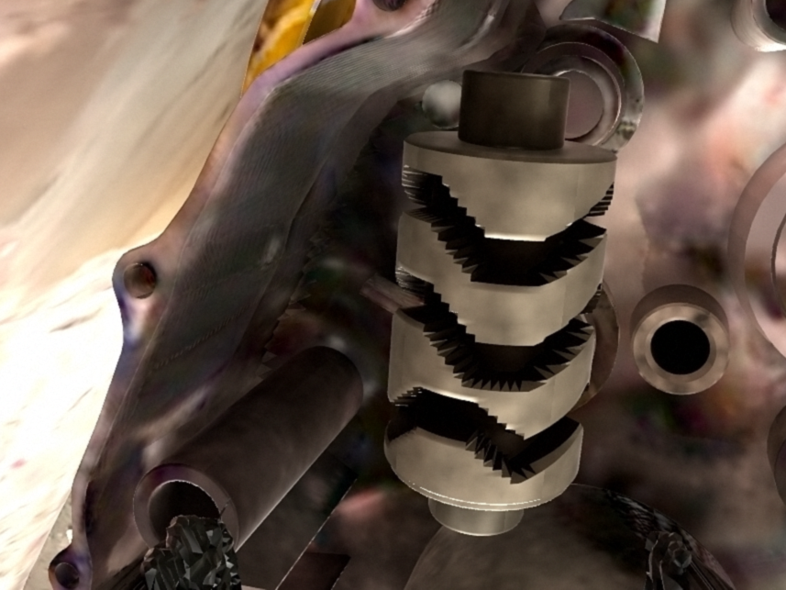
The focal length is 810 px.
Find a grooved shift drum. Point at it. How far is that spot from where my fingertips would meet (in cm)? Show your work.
Where the fingertips would meet: pixel (434, 571), depth ≈ 9.6 cm
Grooved shift drum: pixel (523, 343), depth ≈ 12.8 cm
Ahead = object depth − fingertip depth = 12.8 − 9.6 = 3.2 cm
Right of the fingertips ≈ 1.4 cm
Down from the fingertips ≈ -2.3 cm
Total distance = √(ahead² + right² + down²) = √(3.2² + 1.4² + (-2.3)²) = 4.2 cm
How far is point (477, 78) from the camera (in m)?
0.130
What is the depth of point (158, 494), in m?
0.137
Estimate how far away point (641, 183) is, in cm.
16.4
